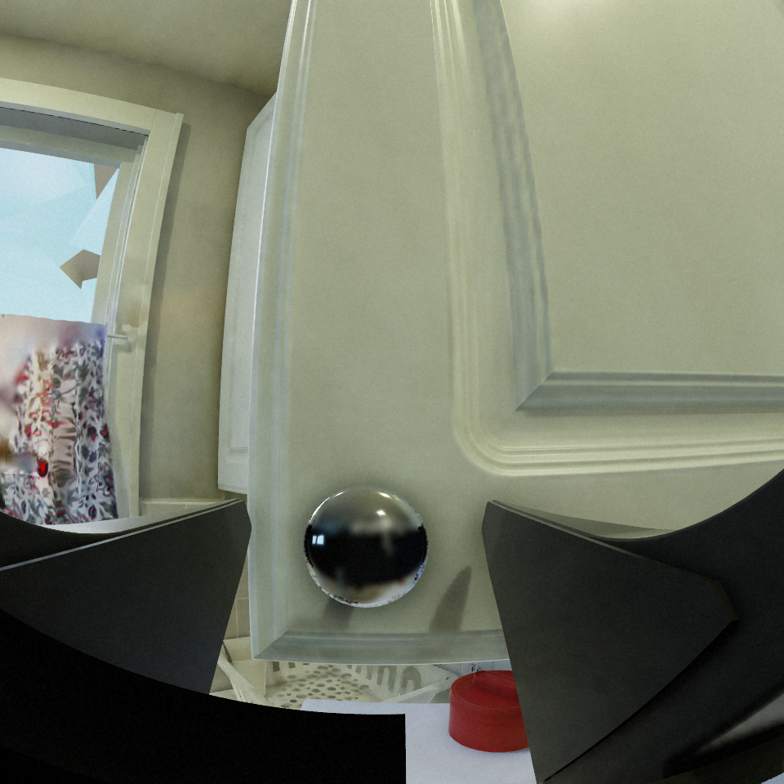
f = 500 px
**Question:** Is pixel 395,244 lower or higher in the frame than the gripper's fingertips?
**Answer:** Pixel 395,244 is higher in the frame.

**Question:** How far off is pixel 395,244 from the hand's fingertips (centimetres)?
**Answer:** 8.0 cm from the fingertips.

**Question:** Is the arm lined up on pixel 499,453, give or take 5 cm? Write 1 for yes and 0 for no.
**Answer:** 1

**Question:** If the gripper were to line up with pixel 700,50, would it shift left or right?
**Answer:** Right, no doubt.

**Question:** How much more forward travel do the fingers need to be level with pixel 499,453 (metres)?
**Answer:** That'd be 0.020 m.

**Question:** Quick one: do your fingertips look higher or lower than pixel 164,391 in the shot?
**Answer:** The fingertips are lower in the shot.

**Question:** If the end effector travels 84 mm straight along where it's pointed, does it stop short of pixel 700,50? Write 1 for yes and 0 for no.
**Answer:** 1

